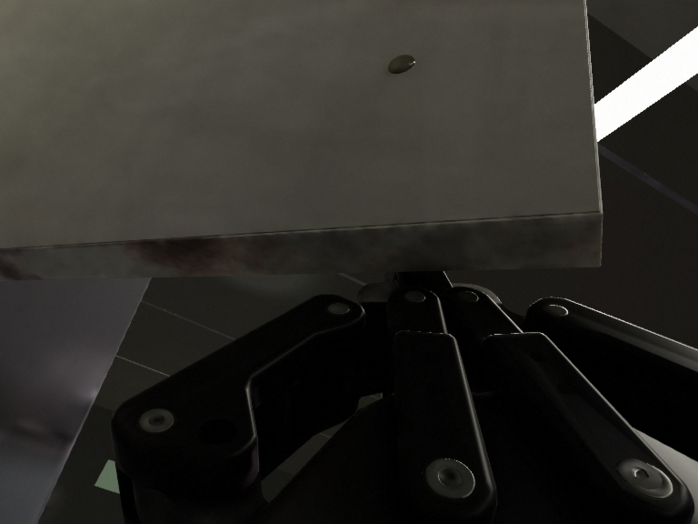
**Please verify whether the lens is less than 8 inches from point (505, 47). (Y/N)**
Y

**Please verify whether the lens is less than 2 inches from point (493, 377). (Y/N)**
N

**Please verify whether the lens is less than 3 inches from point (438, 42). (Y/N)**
N

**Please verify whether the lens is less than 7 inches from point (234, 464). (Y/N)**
Y

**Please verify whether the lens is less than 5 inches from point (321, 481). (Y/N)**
Y

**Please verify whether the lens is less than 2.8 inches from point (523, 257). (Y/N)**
N

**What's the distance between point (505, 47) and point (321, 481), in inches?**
~5.0 inches

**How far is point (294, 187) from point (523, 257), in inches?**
~2.4 inches

